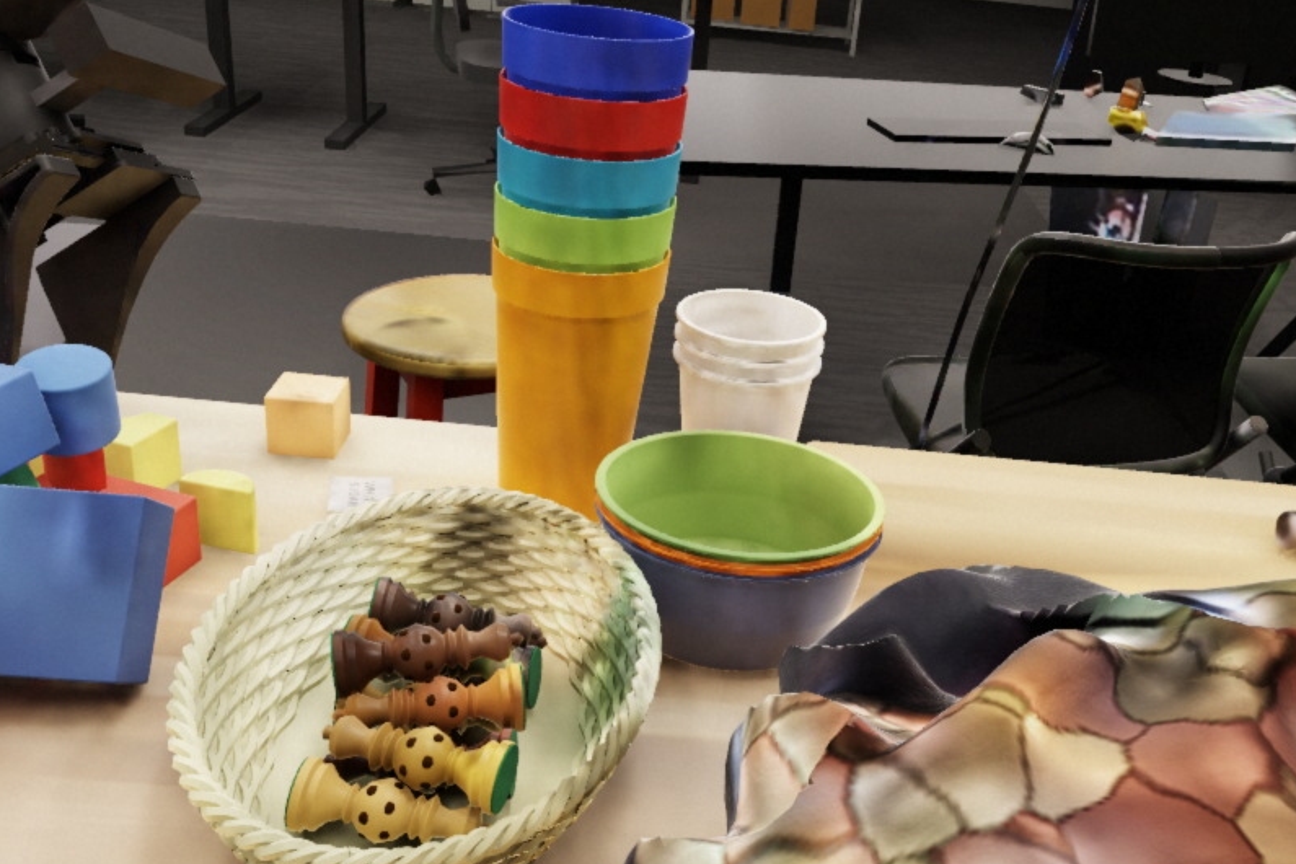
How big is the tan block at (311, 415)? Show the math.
Real span ≈ 5.0 cm
Opposite edges: (266, 411), (350, 419)
Span in pixels = √((350 - 266)² + (419 - 411)²) = 84 px
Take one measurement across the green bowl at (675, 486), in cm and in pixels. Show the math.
Real span ≈ 13.5 cm
Opposite edges: (595, 481), (885, 513)
Span in pixels = √((885 - 595)² + (513 - 481)²) = 292 px
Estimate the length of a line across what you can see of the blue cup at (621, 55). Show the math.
Real span ≈ 8.6 cm
Opposite edges: (502, 43), (689, 62)
Span in pixels = √((689 - 502)² + (62 - 43)²) = 188 px
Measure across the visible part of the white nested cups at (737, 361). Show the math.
Real span ≈ 7.9 cm
Opposite edges: (673, 355), (819, 370)
Span in pixels = √((819 - 673)² + (370 - 355)²) = 147 px
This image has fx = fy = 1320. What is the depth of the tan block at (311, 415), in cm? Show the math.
Depth = focal length · real span / span in pixels = 1320 · 5.0 / 84 = 78.6 cm
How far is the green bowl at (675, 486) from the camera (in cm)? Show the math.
Depth = focal length · real span / span in pixels = 1320 · 13.5 / 292 = 61.0 cm
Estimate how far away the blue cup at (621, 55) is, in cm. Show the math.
Depth = focal length · real span / span in pixels = 1320 · 8.6 / 188 = 60.4 cm
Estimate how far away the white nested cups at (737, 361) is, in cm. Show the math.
Depth = focal length · real span / span in pixels = 1320 · 7.9 / 147 = 70.9 cm
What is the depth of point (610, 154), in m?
0.609
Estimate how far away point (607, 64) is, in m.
0.587
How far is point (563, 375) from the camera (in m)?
0.658
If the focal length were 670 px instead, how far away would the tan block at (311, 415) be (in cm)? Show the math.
Depth = focal length · real span / span in pixels = 670 · 5.0 / 84 = 39.9 cm
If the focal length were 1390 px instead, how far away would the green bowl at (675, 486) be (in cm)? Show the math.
Depth = focal length · real span / span in pixels = 1390 · 13.5 / 292 = 64.3 cm
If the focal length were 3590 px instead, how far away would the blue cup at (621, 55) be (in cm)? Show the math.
Depth = focal length · real span / span in pixels = 3590 · 8.6 / 188 = 164.2 cm
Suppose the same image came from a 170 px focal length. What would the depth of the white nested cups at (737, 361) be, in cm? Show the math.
Depth = focal length · real span / span in pixels = 170 · 7.9 / 147 = 9.1 cm
